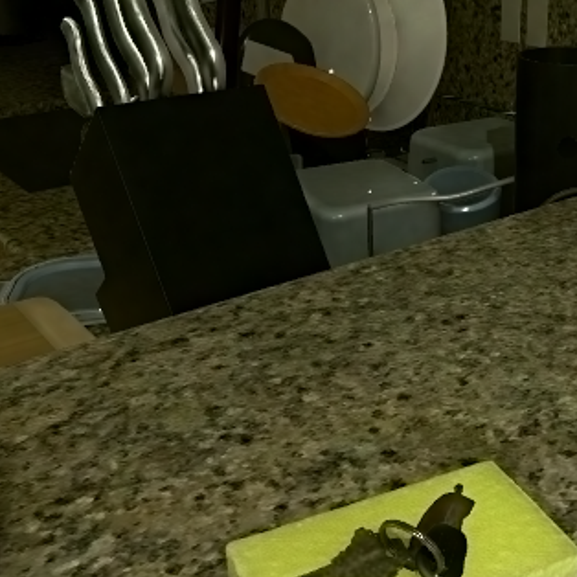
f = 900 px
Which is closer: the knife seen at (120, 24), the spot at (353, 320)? The spot at (353, 320)
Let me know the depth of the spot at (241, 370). 0.502m
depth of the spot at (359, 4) 1.064m
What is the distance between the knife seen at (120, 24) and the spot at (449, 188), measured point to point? 0.345m
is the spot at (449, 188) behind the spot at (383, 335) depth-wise Yep
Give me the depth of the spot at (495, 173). 0.917m
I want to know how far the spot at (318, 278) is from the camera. 0.610m
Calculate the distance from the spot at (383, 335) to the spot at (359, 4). 0.646m
